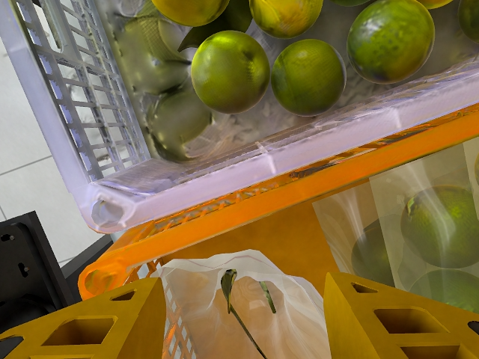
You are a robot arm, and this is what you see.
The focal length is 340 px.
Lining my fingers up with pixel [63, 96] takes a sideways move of 10.0 cm left.
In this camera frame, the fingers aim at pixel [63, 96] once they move up.
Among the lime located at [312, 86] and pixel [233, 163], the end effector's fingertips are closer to pixel [233, 163].
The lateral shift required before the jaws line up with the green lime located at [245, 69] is 0.5 cm right.
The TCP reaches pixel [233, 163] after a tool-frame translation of 0.4 cm left, 3.5 cm down and 14.5 cm forward.
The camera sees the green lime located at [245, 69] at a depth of 23.6 cm.
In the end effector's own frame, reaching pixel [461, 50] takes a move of 19.2 cm right, 2.6 cm up and 23.9 cm forward.
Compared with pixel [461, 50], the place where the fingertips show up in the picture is lower.
